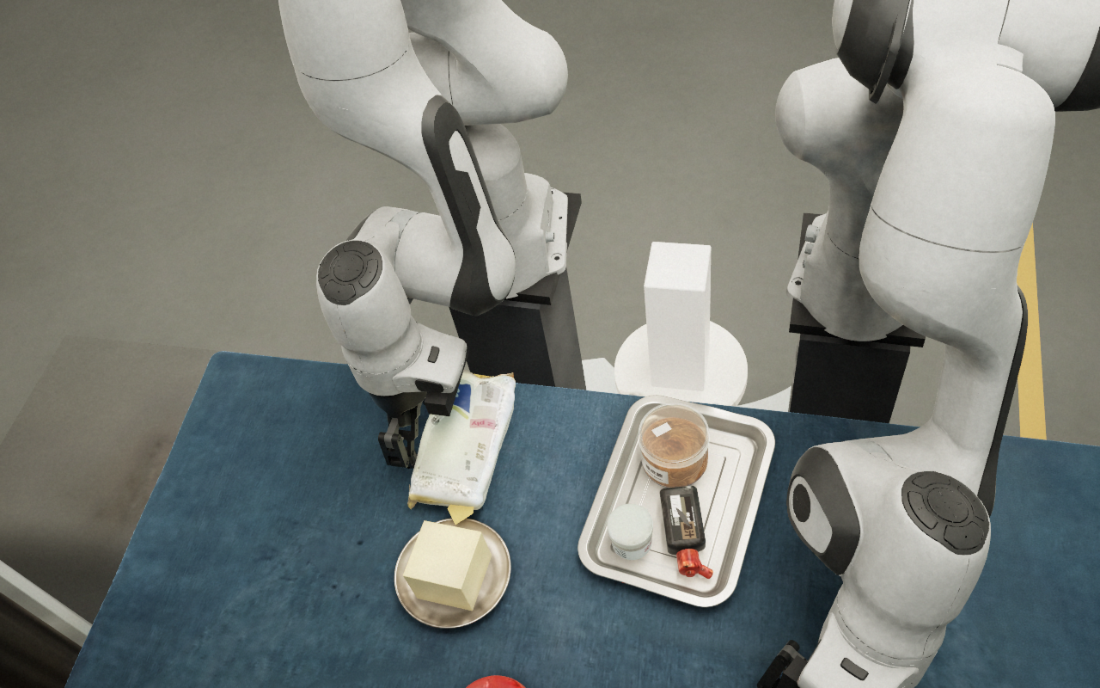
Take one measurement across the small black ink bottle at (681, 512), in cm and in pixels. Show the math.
Physical size ≈ 7.6 cm
Endpoints: (678, 486), (686, 548)
Size in pixels = √((686 - 678)² + (548 - 486)²) = 63 px
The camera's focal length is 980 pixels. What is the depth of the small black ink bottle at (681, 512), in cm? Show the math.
Depth = focal length · physical size / size in pixels = 980 · 7.6 / 63 = 118.2 cm
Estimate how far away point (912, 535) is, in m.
0.728
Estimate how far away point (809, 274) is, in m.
1.273
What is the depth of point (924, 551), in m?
0.724
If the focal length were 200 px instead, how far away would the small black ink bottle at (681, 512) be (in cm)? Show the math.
Depth = focal length · physical size / size in pixels = 200 · 7.6 / 63 = 24.1 cm
